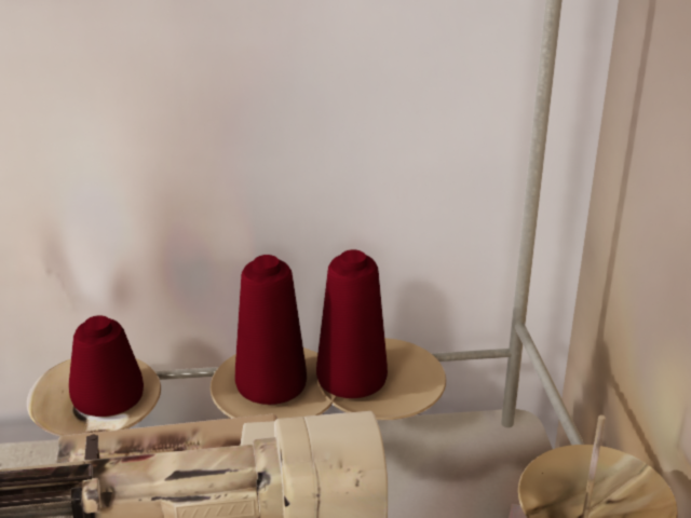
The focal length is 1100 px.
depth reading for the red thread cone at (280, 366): 876 mm
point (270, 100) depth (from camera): 908 mm
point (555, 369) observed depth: 1098 mm
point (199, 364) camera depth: 1046 mm
